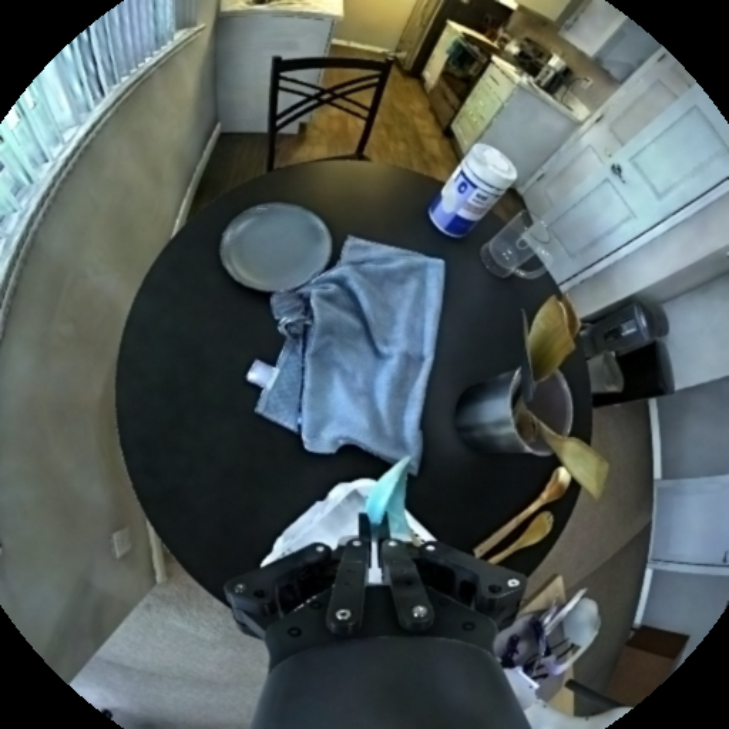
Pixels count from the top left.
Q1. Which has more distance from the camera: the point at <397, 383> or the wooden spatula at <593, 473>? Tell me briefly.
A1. the point at <397, 383>

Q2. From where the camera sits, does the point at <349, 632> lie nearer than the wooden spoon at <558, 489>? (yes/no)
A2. yes

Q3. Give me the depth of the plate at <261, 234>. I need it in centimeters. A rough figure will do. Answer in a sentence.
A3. I'd estimate 50 cm.

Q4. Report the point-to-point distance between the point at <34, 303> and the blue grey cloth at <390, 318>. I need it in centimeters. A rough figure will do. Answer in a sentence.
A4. I'd say 76 cm.

